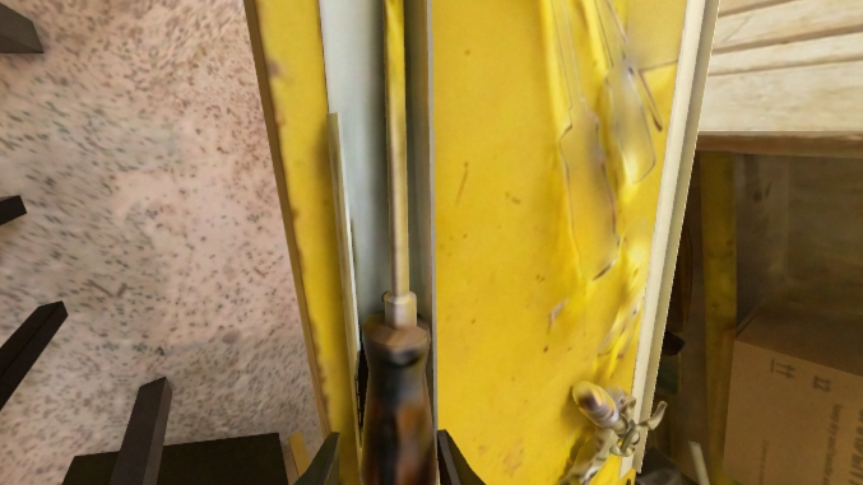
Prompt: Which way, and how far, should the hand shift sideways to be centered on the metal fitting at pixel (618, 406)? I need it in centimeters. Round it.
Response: right: 20 centimeters

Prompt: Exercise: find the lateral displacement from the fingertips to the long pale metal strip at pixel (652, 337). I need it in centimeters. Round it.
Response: right: 28 centimeters

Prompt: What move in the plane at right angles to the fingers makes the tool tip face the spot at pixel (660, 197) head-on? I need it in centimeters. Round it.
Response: right: 24 centimeters, up: 14 centimeters

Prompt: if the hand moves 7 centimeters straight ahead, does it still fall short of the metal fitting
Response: yep

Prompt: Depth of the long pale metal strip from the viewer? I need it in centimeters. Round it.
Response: 33 centimeters

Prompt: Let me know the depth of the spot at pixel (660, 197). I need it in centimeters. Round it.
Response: 28 centimeters

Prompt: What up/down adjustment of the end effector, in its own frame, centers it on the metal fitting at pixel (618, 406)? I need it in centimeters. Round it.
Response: down: 4 centimeters

